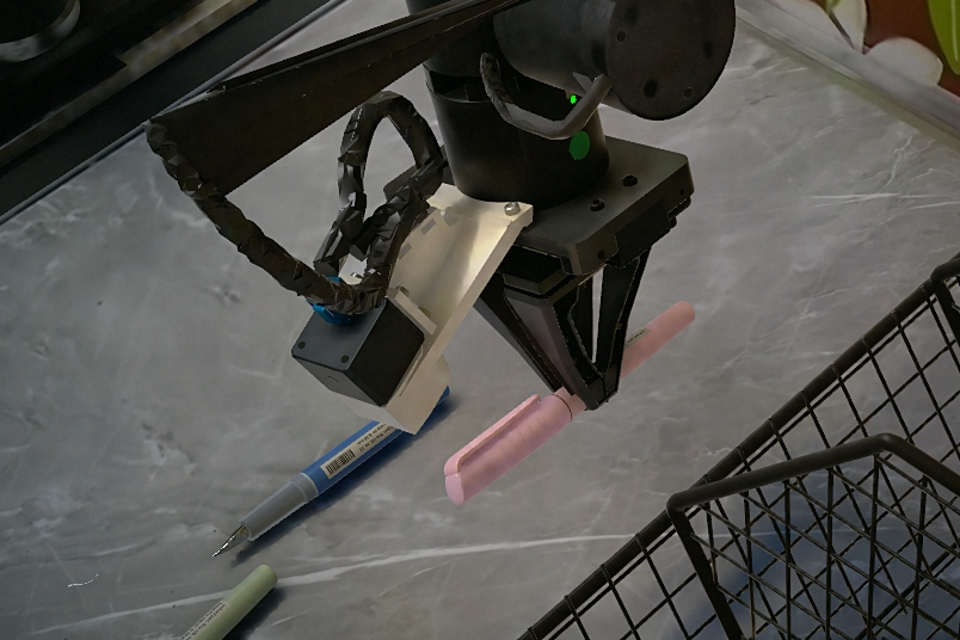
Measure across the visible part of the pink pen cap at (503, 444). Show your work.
Real span ~ 1.7 cm
Edge pixels: (490, 427), (518, 463)
Span in pixels = sqrt((518 - 490)**2 + (463 - 427)**2) = 46 px
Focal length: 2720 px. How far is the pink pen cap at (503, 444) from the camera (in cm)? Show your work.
Distance = focal length * real span / span in pixels = 2720 * 1.7 / 46 = 100.5 cm
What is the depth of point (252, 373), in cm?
116.4
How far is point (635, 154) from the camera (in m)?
0.988
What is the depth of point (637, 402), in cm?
114.3
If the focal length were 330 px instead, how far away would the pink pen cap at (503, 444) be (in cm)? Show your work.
Distance = focal length * real span / span in pixels = 330 * 1.7 / 46 = 12.2 cm
